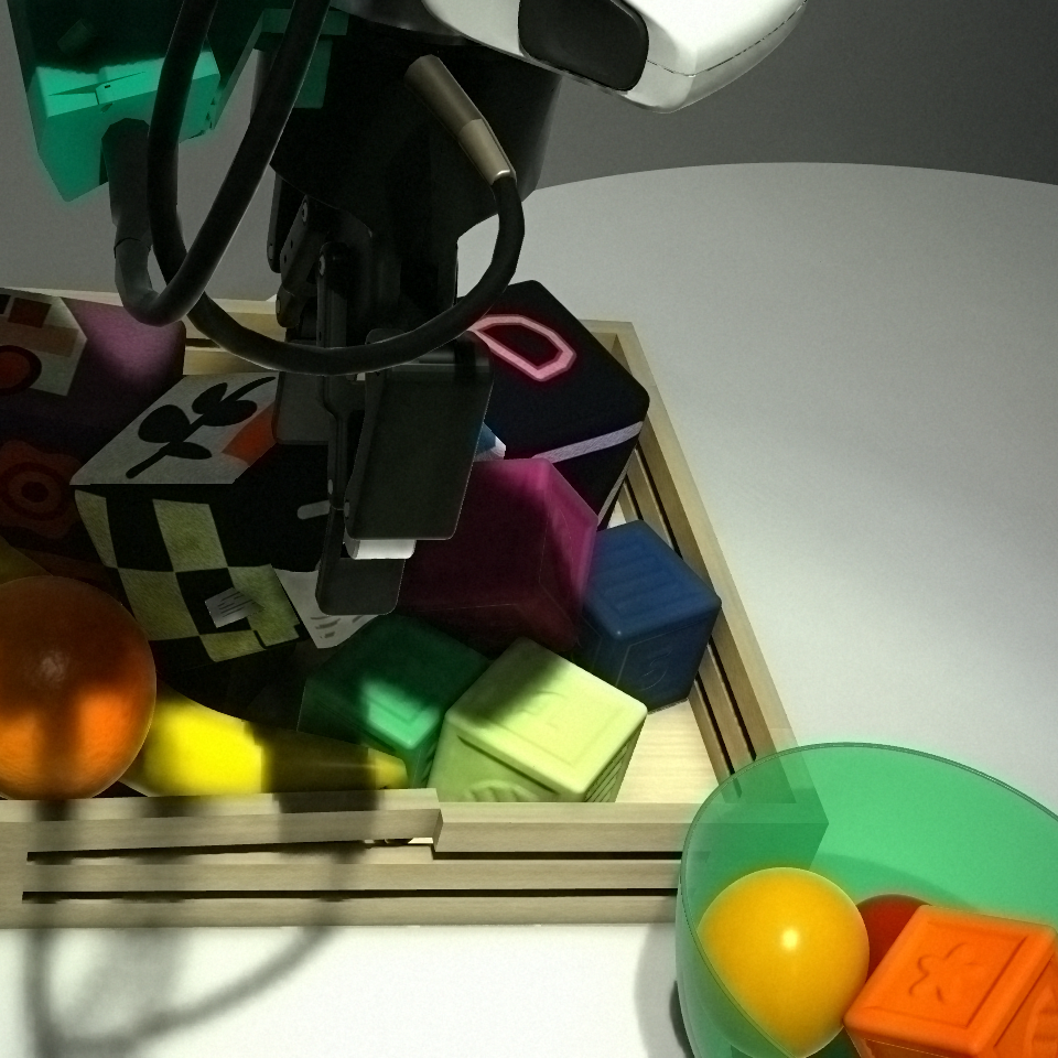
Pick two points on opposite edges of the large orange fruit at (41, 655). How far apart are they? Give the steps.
Physical span: about 6.9 cm
Endpoints: (41, 576), (41, 799)
Span in pixels = 799 - 576 = 223 px
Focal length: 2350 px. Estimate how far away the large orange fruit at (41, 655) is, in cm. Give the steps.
Distance from the camera = focal length * physical span / span in pixels = 2350 * 6.9 / 223 = 72.7 cm
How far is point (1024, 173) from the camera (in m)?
1.50
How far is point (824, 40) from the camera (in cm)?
139.4
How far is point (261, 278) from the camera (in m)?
1.40
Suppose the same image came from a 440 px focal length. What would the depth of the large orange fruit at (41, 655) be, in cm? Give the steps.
Distance from the camera = focal length * physical span / span in pixels = 440 * 6.9 / 223 = 13.6 cm
